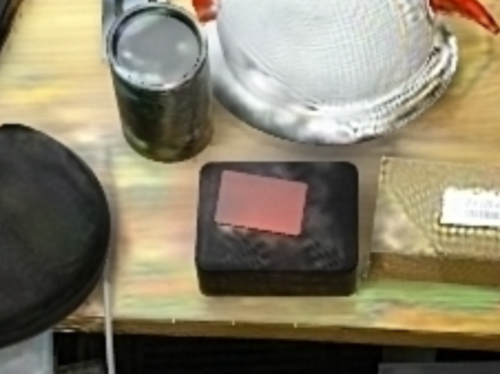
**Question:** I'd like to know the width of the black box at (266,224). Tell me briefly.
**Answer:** The true width of the black box at (266,224) is 0.4 feet.

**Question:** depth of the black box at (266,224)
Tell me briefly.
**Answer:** The range from the camera to the black box at (266,224) is 5.5 feet.

